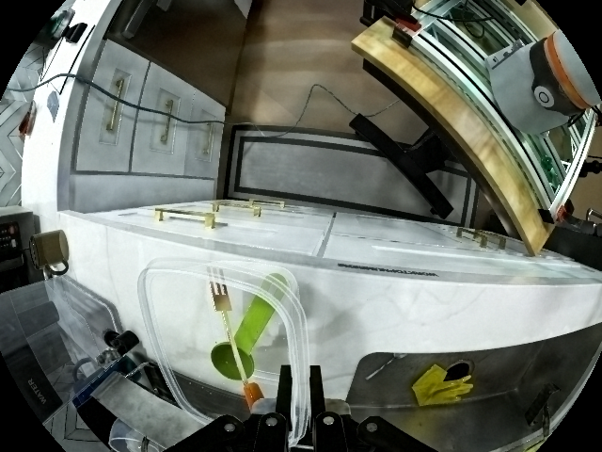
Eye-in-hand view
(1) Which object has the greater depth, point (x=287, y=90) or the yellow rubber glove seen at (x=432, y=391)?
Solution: Point (x=287, y=90) is the more distant one.
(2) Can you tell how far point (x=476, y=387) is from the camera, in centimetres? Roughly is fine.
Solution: It's 41 cm away.
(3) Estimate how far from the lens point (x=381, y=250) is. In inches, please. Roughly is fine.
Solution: Its depth is about 14 in.
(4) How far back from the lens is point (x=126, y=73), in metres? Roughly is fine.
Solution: It's 0.40 m away.
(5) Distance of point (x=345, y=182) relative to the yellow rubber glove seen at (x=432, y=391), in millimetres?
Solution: Approximately 938 mm.
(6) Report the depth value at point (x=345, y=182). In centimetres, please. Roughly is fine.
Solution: It's about 107 cm away.
